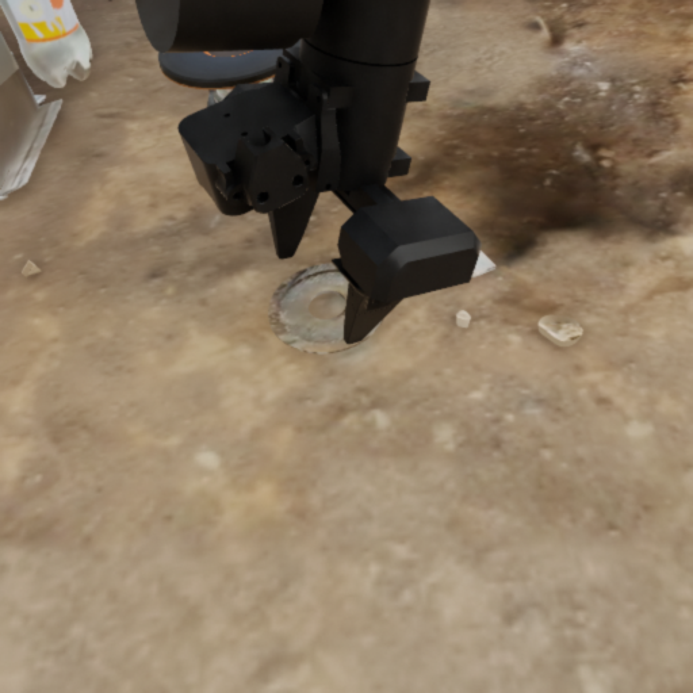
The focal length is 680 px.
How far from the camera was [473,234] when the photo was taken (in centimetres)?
32.4

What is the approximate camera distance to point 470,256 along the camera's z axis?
12.88 inches

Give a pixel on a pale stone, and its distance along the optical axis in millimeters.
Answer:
(551, 329), 403 millimeters

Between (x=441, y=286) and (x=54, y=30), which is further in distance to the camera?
(x=54, y=30)

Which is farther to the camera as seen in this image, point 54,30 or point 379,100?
point 54,30

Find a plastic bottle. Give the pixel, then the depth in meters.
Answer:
[62,42], 0.625 meters

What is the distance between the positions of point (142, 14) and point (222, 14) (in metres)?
0.05

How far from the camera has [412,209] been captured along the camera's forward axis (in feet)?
1.08

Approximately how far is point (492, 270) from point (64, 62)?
1.499ft

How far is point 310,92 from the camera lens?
0.32 m

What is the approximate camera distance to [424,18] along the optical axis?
0.31m

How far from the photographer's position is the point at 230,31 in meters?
0.27

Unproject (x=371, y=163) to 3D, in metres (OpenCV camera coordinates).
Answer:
(0.013, -0.092, 0.344)

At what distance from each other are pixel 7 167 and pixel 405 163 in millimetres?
380

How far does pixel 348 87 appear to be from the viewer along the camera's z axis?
0.31m

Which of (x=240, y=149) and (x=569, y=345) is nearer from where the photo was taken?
(x=240, y=149)

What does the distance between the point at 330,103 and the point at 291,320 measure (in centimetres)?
15.6

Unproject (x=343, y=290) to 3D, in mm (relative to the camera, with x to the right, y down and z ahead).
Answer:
(-2, -37, 446)

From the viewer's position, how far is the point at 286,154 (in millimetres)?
297
